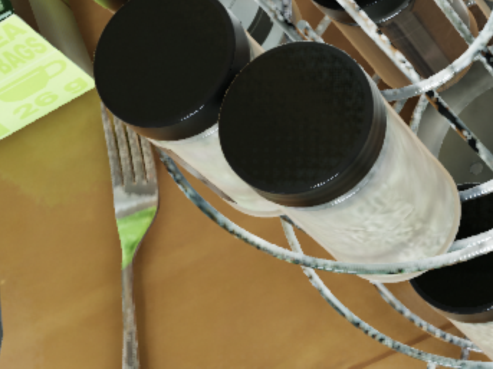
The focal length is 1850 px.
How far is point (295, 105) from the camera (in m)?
0.50
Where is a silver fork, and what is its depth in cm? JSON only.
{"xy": [128, 214], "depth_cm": 78.9}
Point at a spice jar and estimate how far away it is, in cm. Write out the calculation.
Location: (322, 98)
Edge pixels: (282, 210), (399, 115)
Span in the image = √((399 − 282)² + (210 − 115)²) = 151 px
Physical span ≈ 4.3 cm
Distance = focal length × physical span / span in the image = 1850 × 4.3 / 151 = 52.7 cm
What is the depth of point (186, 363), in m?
0.75
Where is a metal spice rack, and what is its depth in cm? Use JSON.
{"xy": [479, 151], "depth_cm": 60.4}
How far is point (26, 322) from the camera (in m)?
0.80
